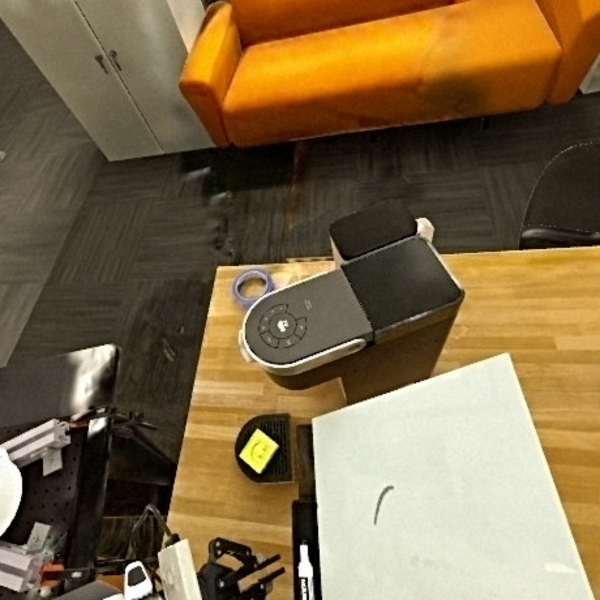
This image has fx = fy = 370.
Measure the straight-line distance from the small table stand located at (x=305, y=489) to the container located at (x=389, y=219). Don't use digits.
Four hundred three millimetres
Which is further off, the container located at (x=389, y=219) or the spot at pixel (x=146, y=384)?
The spot at pixel (x=146, y=384)
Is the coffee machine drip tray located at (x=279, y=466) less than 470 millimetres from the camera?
No
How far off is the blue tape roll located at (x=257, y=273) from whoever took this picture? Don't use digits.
Nine hundred fifteen millimetres
